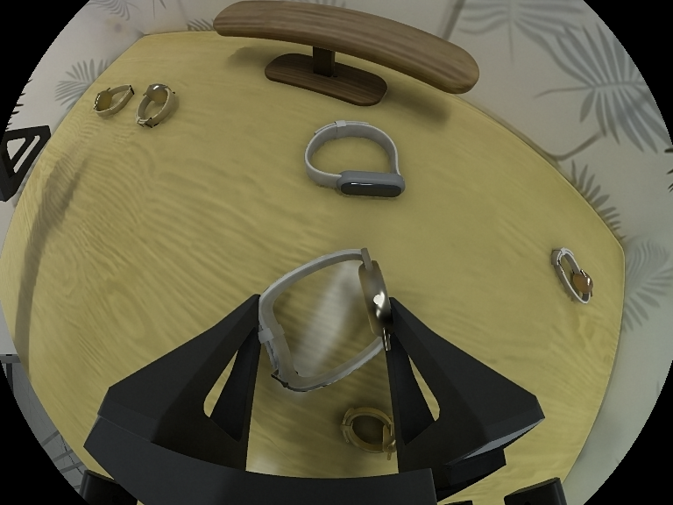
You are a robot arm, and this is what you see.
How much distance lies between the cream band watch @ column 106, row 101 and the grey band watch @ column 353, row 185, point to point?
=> 38.1cm
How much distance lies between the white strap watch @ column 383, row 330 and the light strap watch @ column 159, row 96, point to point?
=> 30.8cm
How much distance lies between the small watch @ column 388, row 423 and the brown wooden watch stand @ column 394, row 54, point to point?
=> 25.6cm
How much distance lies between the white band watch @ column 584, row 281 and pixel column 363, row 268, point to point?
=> 24.0cm
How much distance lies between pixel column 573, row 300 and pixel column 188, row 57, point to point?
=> 56.0cm
